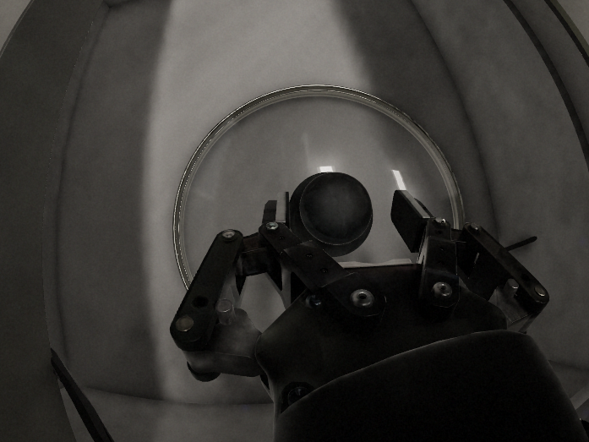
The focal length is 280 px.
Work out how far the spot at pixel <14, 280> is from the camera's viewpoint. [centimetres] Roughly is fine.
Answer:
5 cm
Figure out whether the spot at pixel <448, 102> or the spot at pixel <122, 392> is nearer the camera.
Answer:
the spot at pixel <122, 392>
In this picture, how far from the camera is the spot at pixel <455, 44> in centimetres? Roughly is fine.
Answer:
22 cm
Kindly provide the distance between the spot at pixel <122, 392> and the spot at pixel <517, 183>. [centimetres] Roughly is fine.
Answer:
41 cm
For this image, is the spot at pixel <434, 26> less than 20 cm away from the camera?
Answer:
no
